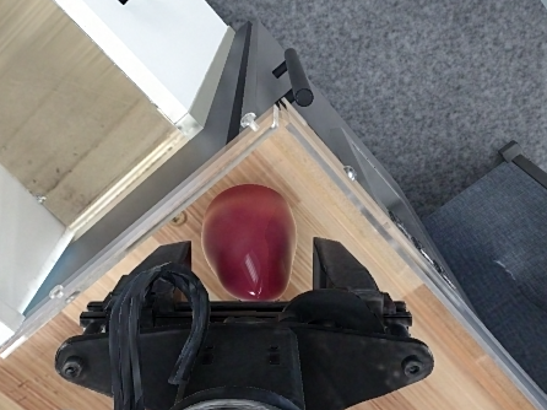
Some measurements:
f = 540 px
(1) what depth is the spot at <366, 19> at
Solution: 77.3 cm
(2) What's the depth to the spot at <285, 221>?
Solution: 21.4 cm
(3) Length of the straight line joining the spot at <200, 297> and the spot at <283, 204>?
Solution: 10.7 cm
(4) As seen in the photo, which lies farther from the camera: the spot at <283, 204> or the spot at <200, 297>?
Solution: the spot at <283, 204>
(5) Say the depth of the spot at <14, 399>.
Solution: 27.4 cm
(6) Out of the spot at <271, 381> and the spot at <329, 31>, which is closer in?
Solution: the spot at <271, 381>
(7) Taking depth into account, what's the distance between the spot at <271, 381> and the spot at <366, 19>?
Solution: 73.2 cm
